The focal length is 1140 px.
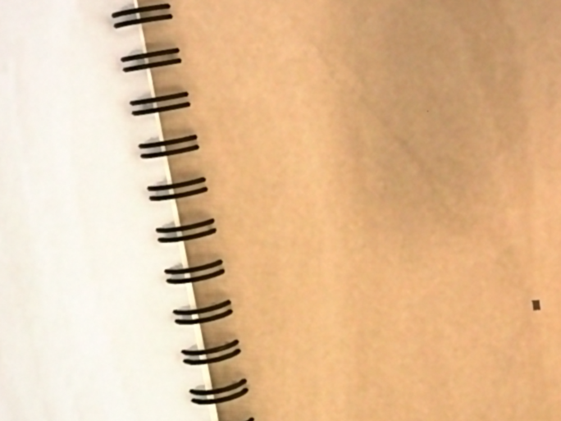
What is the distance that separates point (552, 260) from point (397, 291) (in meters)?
0.032

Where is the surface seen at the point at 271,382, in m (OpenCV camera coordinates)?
(-0.002, 0.035, 0.235)

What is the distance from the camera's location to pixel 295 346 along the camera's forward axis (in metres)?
0.233

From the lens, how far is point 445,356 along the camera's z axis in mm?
221

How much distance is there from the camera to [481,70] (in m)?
0.206

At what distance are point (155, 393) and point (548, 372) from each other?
0.081m

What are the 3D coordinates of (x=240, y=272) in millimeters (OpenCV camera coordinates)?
(-8, 12, 233)

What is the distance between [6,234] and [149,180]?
0.034 meters

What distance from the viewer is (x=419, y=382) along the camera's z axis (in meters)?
0.224

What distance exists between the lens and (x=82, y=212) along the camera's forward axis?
0.235m

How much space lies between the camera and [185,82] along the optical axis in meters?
0.227

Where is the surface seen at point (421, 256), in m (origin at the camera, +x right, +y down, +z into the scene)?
(0.027, 0.009, 0.219)

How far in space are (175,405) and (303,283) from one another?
38 mm

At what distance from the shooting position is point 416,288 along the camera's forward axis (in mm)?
221

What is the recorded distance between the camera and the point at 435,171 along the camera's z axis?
0.214 m

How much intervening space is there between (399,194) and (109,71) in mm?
62

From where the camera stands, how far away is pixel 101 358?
0.786 ft
